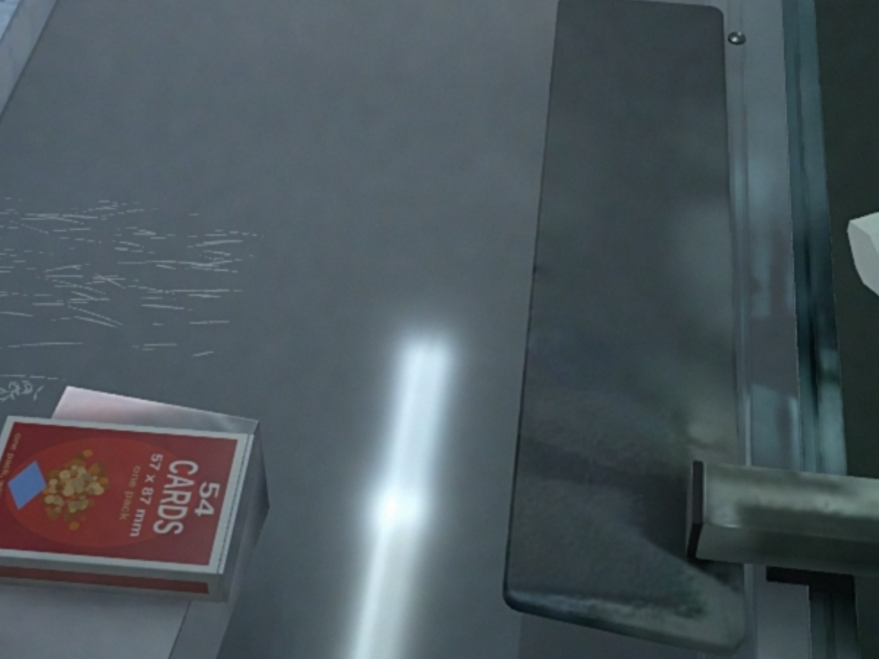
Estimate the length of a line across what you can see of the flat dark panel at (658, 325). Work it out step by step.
True size ≈ 9.3 cm
Endpoints: (527, 315), (735, 332)
Size in the image = √((735 − 527)² + (332 − 315)²) = 209 px
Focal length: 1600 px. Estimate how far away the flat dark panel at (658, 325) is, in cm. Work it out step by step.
Distance from the camera = focal length × true size ÷ size in the image = 1600 × 9.3 ÷ 209 = 71.2 cm
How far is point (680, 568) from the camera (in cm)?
62.4
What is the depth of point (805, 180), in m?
0.818
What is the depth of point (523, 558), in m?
0.626
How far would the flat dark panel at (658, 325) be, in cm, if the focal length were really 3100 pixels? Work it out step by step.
Distance from the camera = focal length × true size ÷ size in the image = 3100 × 9.3 ÷ 209 = 137.9 cm
